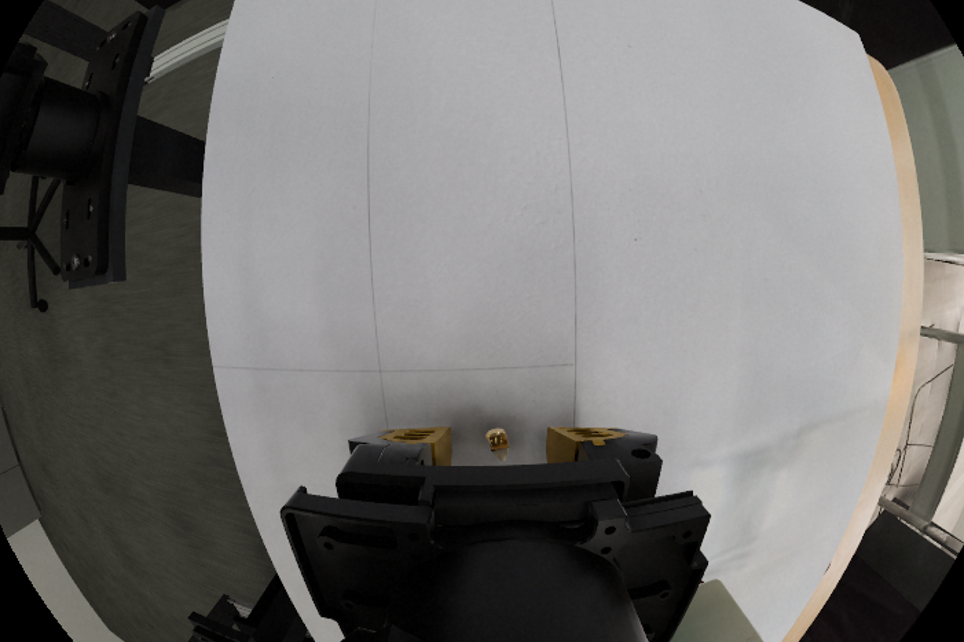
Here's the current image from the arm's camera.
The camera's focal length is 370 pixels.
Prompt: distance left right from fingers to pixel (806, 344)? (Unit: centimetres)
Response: right 19.0 cm

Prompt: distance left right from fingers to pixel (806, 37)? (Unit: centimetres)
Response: right 22.5 cm

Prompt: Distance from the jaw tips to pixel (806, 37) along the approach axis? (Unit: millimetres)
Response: 6 mm

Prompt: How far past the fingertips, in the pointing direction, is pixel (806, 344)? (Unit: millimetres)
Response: 6 mm

